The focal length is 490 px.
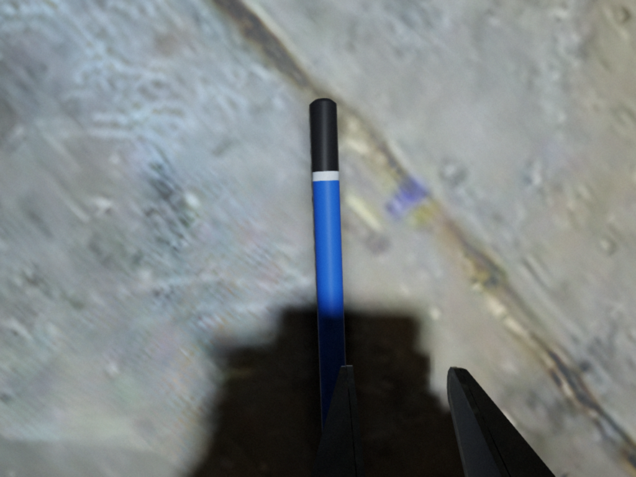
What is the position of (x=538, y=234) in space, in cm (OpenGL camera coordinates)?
(6.4, 0.1, -14.1)

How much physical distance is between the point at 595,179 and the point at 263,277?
0.099 meters

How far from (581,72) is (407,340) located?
3.55 inches

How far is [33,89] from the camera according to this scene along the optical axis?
0.140 metres

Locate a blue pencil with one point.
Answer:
(328, 189)

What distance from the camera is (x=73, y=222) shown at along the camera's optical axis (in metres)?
0.143

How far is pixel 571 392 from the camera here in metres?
0.144

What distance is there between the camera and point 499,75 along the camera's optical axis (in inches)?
5.43

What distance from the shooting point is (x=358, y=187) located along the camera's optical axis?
141mm

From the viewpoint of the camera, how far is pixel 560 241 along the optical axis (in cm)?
14.1

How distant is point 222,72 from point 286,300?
0.223 ft

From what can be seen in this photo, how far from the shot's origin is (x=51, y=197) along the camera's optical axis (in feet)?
0.468

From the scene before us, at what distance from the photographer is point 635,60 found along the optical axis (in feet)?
0.449

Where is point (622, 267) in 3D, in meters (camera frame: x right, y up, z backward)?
(0.088, -0.008, -0.141)

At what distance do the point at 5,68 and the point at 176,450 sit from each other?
0.401 feet
